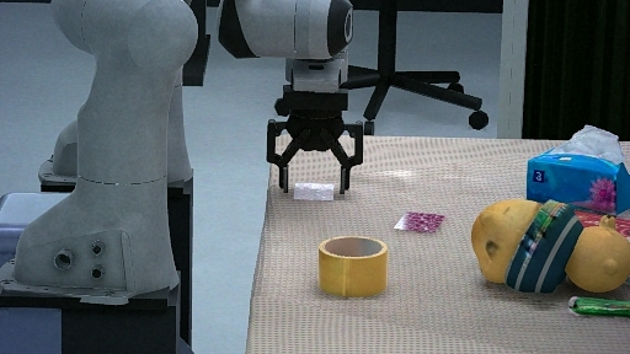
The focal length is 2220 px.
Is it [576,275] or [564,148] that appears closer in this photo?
[576,275]

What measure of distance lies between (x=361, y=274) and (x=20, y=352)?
48.6 cm

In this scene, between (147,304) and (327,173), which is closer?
(147,304)

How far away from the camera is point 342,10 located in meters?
3.019

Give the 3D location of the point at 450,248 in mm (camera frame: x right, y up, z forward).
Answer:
(181, -96, 2963)

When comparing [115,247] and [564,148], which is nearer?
[115,247]

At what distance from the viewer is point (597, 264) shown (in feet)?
9.018

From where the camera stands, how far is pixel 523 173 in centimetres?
334.0

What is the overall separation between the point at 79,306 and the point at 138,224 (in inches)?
4.83

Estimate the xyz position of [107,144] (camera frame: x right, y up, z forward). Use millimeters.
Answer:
(-249, 39, 2676)

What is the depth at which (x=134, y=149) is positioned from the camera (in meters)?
2.679

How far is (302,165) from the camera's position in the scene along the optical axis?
3357 mm

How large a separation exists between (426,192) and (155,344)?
642 mm

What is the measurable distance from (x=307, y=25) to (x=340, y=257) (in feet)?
1.312

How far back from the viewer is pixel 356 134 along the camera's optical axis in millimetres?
3168

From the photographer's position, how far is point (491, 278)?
110.17 inches

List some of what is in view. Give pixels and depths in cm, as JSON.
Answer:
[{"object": "green snack packet", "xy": [576, 302], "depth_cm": 272.0}, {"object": "yellow plush toy", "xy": [548, 239], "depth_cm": 275.3}, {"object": "pink patterned square", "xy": [434, 221], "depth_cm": 307.2}, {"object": "yellow tape roll", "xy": [356, 258], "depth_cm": 274.3}]

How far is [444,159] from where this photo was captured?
3412 millimetres
